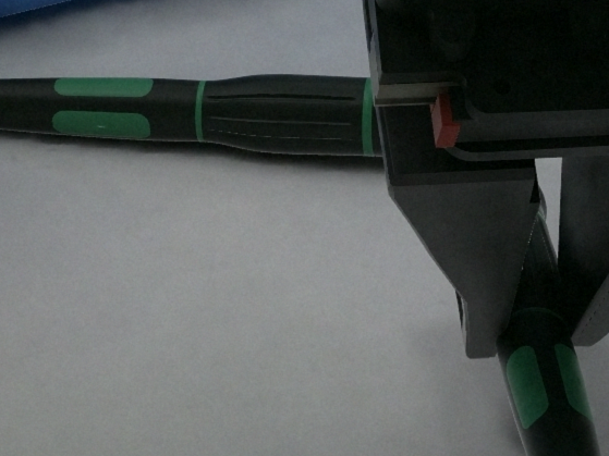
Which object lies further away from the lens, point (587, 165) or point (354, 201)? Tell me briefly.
Looks like point (354, 201).
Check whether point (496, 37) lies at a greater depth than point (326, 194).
No
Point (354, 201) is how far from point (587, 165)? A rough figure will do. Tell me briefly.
approx 10 centimetres
